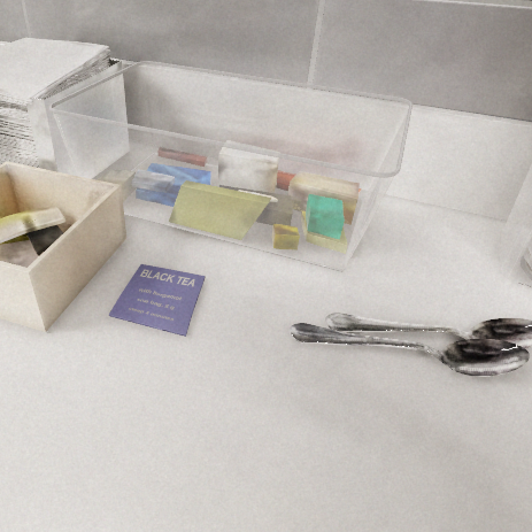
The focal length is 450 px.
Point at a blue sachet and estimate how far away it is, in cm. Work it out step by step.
Pixel: (172, 294)
Opposite edges: (125, 287), (195, 306)
Span in the image = sqrt((195 - 125)^2 + (306 - 287)^2) = 73 px
Actual span ≈ 6.5 cm
Distance from the camera = focal length * actual span / span in the image = 450 * 6.5 / 73 = 40.1 cm
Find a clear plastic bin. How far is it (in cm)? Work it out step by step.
Pixel: (155, 168)
Opposite edges: (57, 125), (388, 188)
Span in the image = sqrt((388 - 57)^2 + (188 - 125)^2) = 337 px
Actual span ≈ 30.7 cm
Distance from the camera = focal length * actual span / span in the image = 450 * 30.7 / 337 = 41.0 cm
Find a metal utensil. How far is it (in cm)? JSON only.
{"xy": [501, 361], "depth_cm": 33.6}
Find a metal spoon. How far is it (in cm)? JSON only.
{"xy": [500, 330], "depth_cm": 36.6}
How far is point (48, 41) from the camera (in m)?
0.570
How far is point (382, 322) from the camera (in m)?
0.372
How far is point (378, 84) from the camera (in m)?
0.495
